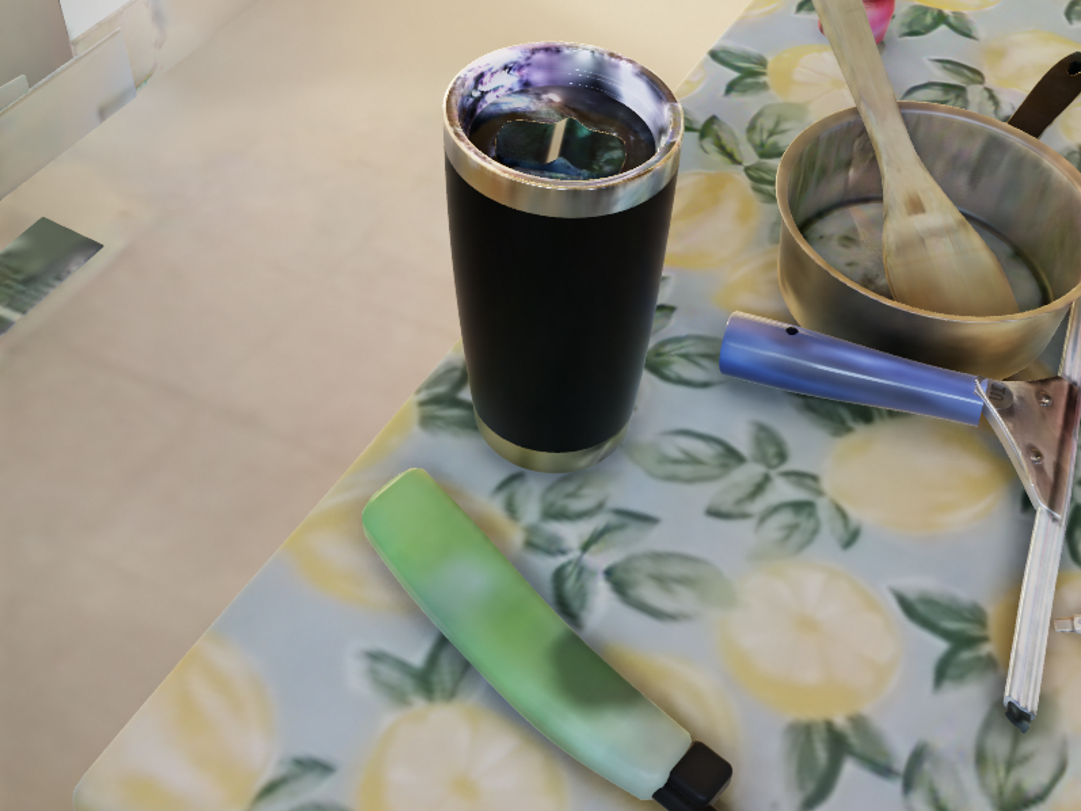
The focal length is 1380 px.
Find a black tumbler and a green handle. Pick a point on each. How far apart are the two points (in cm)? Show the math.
Black tumbler: at (529, 244), depth ≈ 49.6 cm
Green handle: at (528, 663), depth ≈ 52.3 cm
Gap in the image plane ≈ 15.5 cm
Depth gap = 52.3 - 49.6 = 2.7 cm
Total distance = sqrt(gap in the image plane^2 + depth gap^2) = sqrt(15.5^2 + 2.7^2) = 15.7 cm
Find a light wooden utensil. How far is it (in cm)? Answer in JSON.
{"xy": [928, 269], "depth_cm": 68.9}
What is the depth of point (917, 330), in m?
0.635
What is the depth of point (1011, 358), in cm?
66.2
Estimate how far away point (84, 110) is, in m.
1.827
